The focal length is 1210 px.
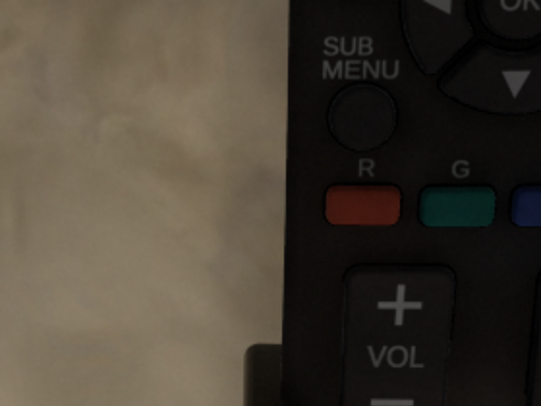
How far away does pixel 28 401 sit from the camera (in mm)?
253

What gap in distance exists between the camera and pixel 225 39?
229mm

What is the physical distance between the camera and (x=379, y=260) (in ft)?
0.46

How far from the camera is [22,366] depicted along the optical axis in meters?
0.25

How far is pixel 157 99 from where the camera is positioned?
237 millimetres

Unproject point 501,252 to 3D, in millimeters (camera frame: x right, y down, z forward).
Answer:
(27, 6, 139)

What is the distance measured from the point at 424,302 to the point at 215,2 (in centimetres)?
10.4

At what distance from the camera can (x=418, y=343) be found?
141mm

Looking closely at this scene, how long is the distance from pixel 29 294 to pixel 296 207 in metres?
0.12

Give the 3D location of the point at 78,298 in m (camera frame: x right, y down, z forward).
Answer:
(-0.040, 0.020, 0.250)

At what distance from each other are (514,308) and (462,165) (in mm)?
19

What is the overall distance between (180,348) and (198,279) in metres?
0.02

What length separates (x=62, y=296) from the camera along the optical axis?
0.817 feet

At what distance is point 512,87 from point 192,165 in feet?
0.38

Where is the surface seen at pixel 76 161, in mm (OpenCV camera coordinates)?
(-38, -8, 236)

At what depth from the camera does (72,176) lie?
23.7 centimetres

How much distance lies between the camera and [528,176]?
0.14m
